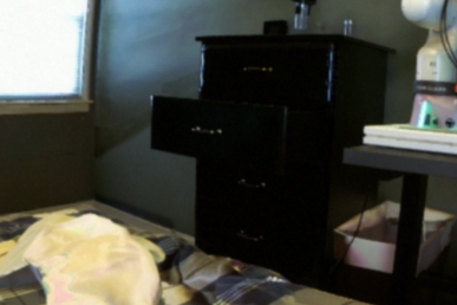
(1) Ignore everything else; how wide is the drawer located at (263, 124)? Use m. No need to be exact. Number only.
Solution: 0.2
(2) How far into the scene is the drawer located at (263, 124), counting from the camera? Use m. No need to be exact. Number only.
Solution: 1.4
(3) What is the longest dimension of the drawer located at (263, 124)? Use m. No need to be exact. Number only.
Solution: 0.6
